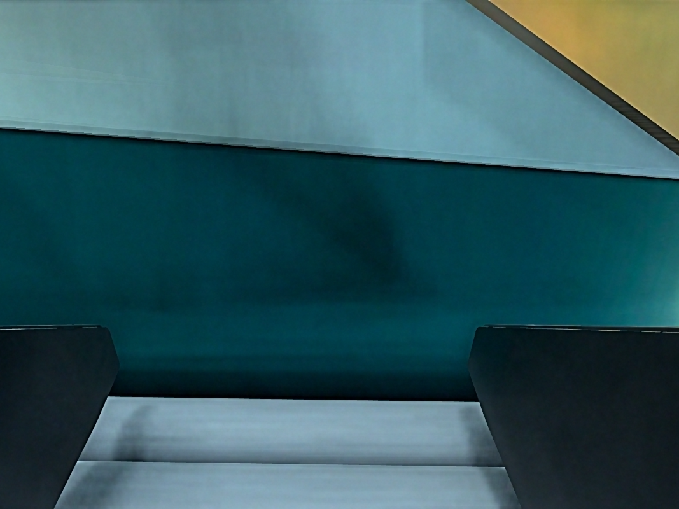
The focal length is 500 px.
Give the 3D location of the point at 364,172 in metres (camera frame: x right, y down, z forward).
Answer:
(0.005, -0.018, 0.109)

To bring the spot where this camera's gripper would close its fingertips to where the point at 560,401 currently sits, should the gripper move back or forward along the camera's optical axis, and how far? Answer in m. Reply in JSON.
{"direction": "back", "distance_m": 0.033}

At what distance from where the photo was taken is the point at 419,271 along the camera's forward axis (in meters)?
0.118

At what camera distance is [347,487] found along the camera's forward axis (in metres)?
0.098

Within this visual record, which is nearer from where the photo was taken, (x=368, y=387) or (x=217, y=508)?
(x=217, y=508)

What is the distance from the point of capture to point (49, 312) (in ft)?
0.385

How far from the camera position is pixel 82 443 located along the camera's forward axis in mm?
87

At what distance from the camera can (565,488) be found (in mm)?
69

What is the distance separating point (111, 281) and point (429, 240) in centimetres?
7.5

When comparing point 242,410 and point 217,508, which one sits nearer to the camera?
point 217,508

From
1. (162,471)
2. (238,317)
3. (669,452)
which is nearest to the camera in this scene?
(669,452)

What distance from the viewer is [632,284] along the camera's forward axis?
122 mm

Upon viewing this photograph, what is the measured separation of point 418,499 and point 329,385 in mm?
39

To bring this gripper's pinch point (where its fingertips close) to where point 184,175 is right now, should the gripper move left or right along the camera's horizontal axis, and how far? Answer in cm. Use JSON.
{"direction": "left", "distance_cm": 2.4}

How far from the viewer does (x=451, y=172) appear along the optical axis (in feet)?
0.360

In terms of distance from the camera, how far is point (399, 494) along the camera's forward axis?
0.097 meters

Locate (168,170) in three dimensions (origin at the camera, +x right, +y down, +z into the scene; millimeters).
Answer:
(-37, -18, 107)

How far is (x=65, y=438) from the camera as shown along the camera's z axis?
8.1 cm

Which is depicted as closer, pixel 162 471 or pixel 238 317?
pixel 162 471

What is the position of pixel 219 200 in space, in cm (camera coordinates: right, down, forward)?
(-2.7, -1.2, 11.0)

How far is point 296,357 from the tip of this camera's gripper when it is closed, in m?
0.024

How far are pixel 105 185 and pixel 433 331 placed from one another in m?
0.084

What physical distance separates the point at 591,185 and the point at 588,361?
0.203 feet

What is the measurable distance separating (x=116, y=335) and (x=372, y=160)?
7.5 cm

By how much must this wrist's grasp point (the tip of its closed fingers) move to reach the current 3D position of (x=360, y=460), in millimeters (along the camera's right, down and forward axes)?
(14, 27, 8)

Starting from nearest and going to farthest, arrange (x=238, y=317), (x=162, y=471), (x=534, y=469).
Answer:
(x=534, y=469), (x=162, y=471), (x=238, y=317)
